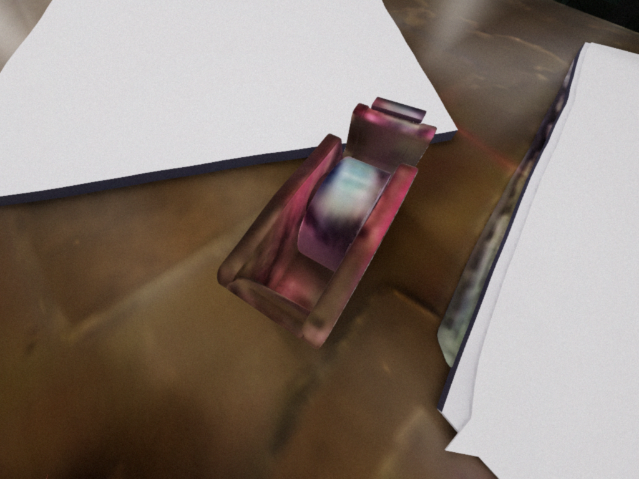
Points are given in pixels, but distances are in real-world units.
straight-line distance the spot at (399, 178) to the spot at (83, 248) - 23.4 centimeters
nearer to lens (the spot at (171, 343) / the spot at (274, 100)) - the spot at (171, 343)
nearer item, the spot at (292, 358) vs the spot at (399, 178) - the spot at (399, 178)
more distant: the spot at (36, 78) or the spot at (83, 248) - the spot at (36, 78)
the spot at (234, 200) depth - 17.6 centimeters
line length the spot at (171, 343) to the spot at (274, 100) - 22.7 centimeters
